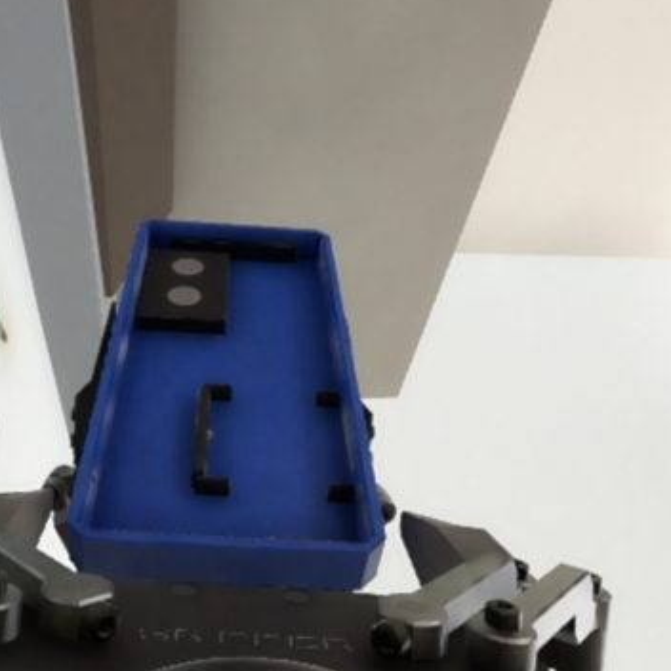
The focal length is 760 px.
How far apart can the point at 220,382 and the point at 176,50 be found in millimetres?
469

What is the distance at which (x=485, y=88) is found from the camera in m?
0.74

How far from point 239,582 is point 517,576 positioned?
7.9cm

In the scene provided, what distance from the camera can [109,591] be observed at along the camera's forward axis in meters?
0.12

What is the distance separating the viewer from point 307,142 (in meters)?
0.75

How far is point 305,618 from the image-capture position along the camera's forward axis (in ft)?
0.42

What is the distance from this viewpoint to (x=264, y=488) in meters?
0.23

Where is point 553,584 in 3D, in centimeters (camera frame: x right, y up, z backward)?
(3.7, -4.3, -14.1)

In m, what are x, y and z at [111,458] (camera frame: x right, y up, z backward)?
(-0.070, -0.038, -0.231)

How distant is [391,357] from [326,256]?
769 millimetres

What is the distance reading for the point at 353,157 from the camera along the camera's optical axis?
77.6 cm

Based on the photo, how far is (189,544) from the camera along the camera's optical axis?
7.67 inches

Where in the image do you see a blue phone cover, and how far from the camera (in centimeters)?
(235, 336), 29.0 centimeters

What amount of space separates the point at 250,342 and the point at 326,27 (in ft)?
1.49

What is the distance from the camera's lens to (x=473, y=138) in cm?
78.4
